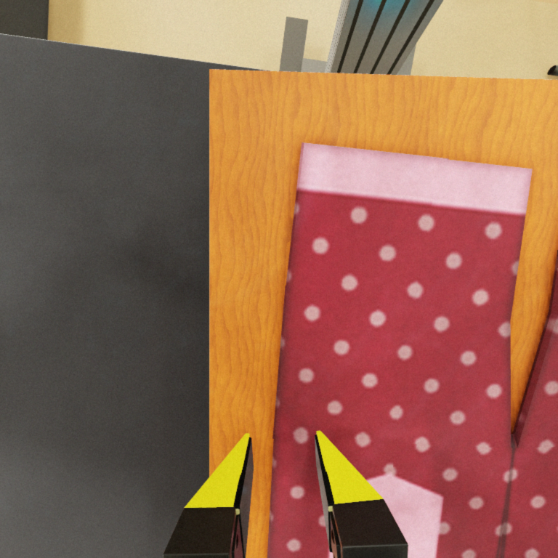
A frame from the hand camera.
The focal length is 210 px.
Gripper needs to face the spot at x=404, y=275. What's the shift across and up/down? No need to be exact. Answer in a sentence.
In the wrist camera view, aligning the jaws with the spot at x=404, y=275 takes a move of 6 centimeters to the right and 9 centimeters up.
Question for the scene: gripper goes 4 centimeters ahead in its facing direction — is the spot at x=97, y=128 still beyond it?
yes
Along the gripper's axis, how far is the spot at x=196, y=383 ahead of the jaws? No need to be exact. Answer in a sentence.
The axial distance from the jaws to the spot at x=196, y=383 is 9 centimeters.
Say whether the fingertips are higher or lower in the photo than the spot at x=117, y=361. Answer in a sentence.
The fingertips are lower in the photo.
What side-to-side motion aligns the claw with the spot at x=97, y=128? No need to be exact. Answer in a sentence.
Measured sideways from the fingers, the position of the spot at x=97, y=128 is 16 centimeters to the left.
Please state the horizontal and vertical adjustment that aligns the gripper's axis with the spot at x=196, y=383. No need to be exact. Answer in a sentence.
To line the gripper up with the spot at x=196, y=383 in its own frame, it should move 8 centimeters to the left and 2 centimeters down.
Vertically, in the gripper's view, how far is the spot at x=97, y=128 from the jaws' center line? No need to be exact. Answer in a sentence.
The vertical component of the spot at x=97, y=128's offset from the gripper axis, in the wrist image, is 22 centimeters up.
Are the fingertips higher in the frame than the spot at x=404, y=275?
No.
